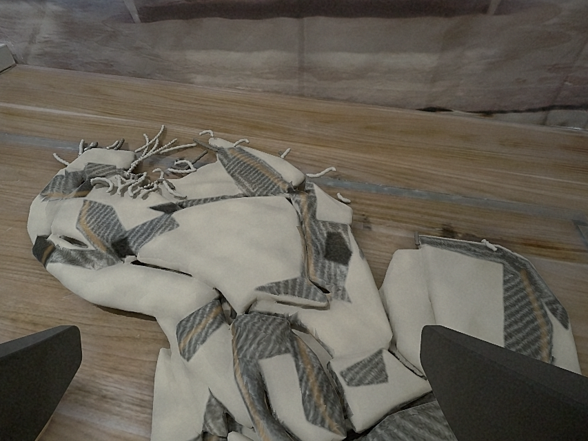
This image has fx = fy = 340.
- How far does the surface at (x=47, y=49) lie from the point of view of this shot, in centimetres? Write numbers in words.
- seventy-two centimetres
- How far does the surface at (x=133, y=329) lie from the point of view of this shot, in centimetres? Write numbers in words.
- thirty-four centimetres
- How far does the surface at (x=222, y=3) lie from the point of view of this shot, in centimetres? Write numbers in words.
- sixty centimetres
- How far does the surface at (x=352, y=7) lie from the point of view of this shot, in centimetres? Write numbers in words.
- fifty-nine centimetres
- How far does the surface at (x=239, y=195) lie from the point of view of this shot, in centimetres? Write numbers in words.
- forty-five centimetres
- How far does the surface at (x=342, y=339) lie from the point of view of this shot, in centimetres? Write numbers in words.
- thirty-two centimetres
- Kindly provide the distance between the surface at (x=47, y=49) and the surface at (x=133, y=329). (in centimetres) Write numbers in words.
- seventy-two centimetres
